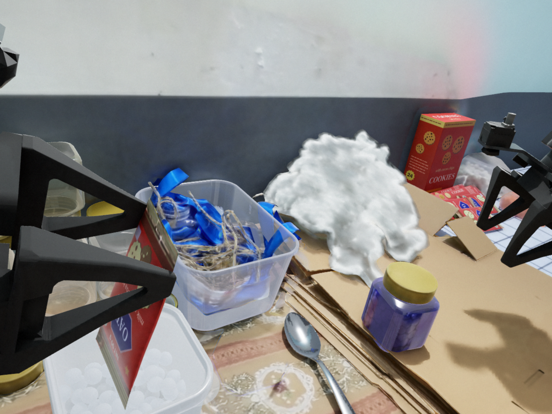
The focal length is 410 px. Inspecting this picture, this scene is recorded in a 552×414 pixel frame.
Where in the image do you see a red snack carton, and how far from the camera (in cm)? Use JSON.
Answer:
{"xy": [439, 145], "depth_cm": 83.5}

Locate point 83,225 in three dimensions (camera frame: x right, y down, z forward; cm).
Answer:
(-11.7, 1.1, 24.9)

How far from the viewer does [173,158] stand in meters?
0.570

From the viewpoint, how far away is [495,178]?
50.2 centimetres

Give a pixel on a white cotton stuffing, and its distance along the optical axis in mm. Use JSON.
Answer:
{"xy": [381, 207], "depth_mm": 632}

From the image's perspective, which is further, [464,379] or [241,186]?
[241,186]

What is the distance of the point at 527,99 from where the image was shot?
1087 millimetres

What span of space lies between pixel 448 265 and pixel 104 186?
0.573 metres

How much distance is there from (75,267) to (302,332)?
365 mm

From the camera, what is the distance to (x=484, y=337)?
0.516m

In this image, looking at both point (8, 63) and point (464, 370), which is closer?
point (8, 63)

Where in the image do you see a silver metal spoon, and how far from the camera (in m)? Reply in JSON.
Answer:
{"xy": [305, 347], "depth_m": 0.475}

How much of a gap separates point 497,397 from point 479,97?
0.730 meters

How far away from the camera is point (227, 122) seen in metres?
0.594

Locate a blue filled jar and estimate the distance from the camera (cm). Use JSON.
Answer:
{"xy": [388, 312], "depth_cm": 44.6}

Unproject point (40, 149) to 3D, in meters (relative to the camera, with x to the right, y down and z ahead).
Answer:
(-0.126, -0.031, 0.220)

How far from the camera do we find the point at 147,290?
207 mm

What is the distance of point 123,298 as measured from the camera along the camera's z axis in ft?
0.670

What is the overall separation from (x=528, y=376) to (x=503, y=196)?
0.584 metres

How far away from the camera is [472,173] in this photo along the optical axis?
0.978 metres

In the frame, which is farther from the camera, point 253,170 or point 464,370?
point 253,170
